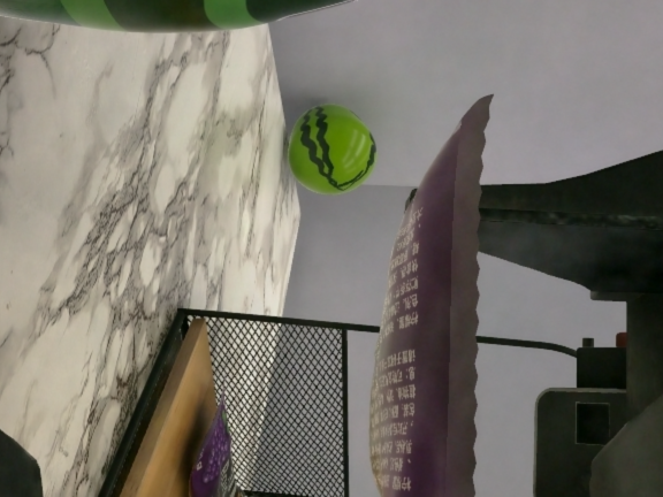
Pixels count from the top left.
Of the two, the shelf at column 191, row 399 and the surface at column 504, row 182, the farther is the surface at column 504, row 182.
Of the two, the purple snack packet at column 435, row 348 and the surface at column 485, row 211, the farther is the surface at column 485, row 211.
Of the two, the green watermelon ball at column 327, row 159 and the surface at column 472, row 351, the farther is the green watermelon ball at column 327, row 159.
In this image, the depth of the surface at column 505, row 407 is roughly 76.4 cm.
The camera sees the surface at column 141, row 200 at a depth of 43.5 cm.
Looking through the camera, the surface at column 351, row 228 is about 89.0 cm away.
